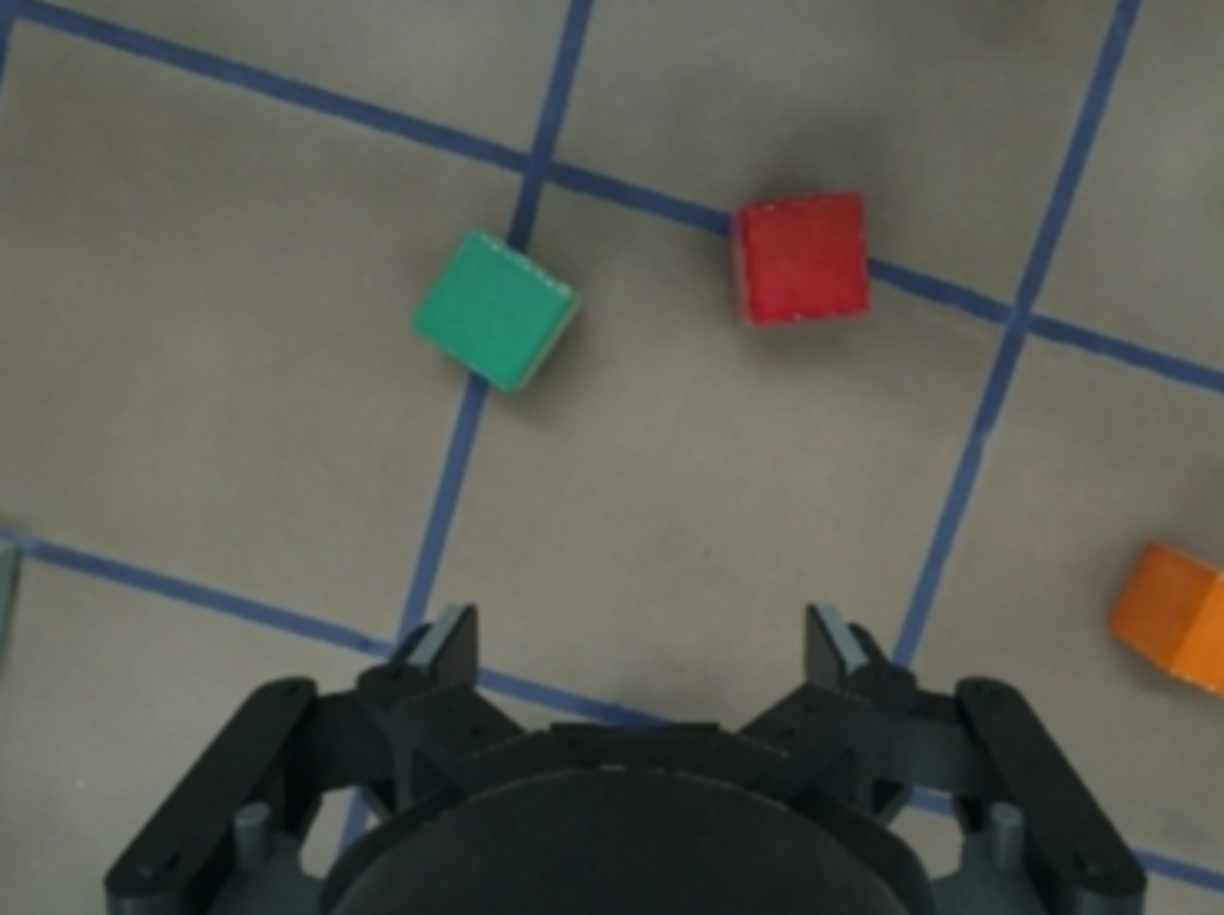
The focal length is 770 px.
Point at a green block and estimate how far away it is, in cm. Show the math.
Location: (499, 333)
Edges: (441, 274), (550, 348)
Apparent span = sqrt((550 - 441)**2 + (348 - 274)**2) = 132 px
Real span ~ 5.4 cm
Distance from the camera = focal length * real span / apparent span = 770 * 5.4 / 132 = 31.5 cm
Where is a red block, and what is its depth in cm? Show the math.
Location: (791, 260)
Edges: (733, 266), (865, 251)
Apparent span = sqrt((865 - 733)**2 + (266 - 251)**2) = 133 px
Real span ~ 5.5 cm
Distance from the camera = focal length * real span / apparent span = 770 * 5.5 / 133 = 31.8 cm
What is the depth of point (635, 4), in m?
0.348
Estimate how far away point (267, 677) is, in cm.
38.3
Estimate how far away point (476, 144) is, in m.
0.354
